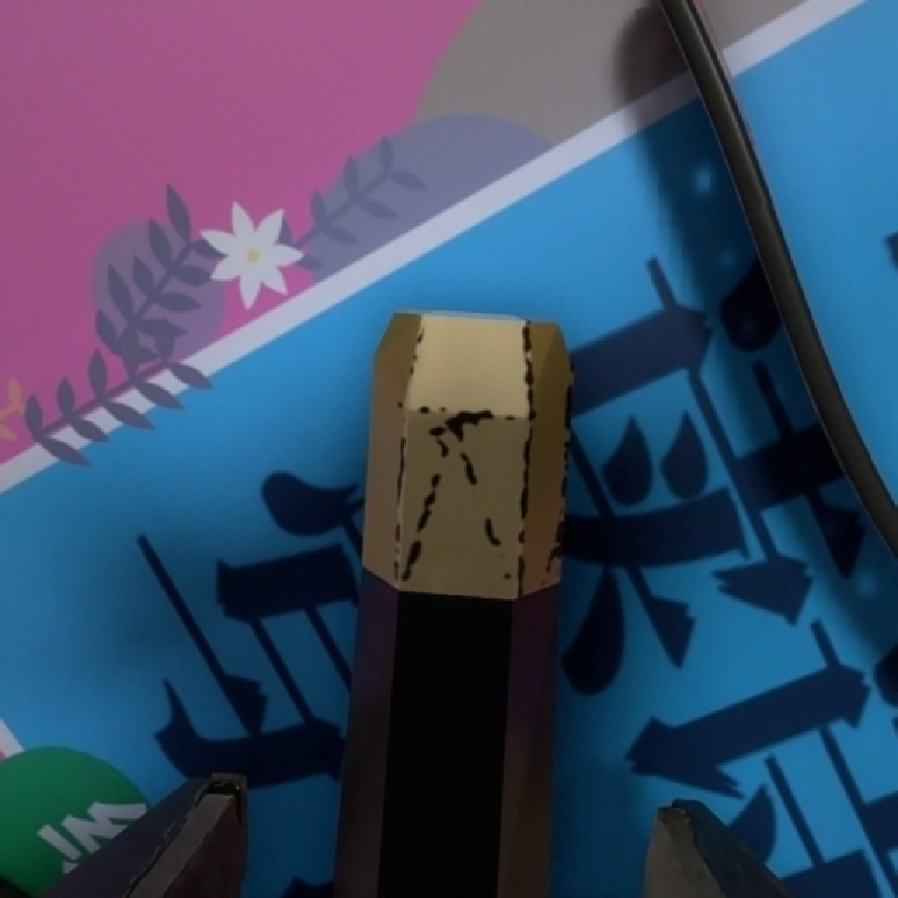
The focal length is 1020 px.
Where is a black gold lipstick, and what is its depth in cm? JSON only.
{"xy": [439, 611], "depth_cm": 9.5}
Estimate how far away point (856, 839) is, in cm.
11.7
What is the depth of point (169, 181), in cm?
10.6
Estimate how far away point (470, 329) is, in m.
0.09
